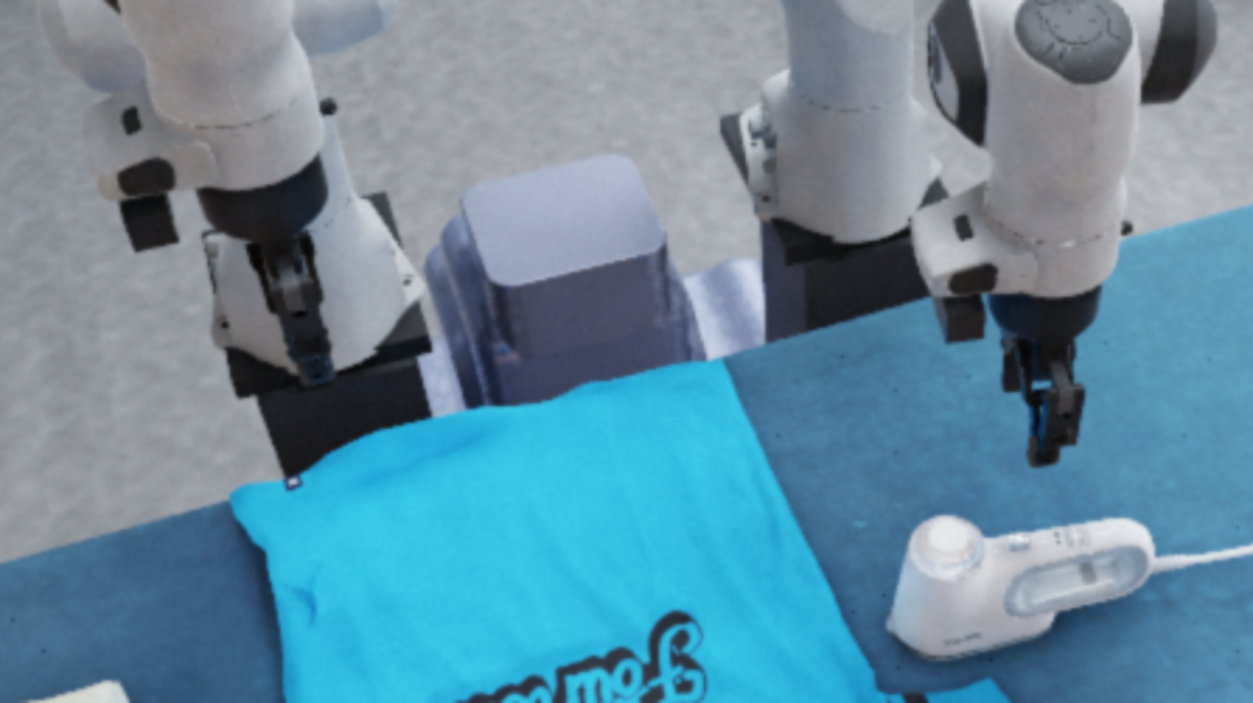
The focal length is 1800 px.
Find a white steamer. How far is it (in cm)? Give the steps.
Position in the image: (934, 597)
Endpoints: (897, 587), (1129, 591)
Size in pixels = √((1129 − 897)² + (591 − 587)²) = 232 px
Actual size ≈ 18.2 cm
Depth = focal length × actual size ÷ size in pixels = 1800 × 18.2 ÷ 232 = 141.2 cm
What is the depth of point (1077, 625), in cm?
141.0
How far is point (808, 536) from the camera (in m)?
1.463
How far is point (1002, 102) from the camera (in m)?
1.049
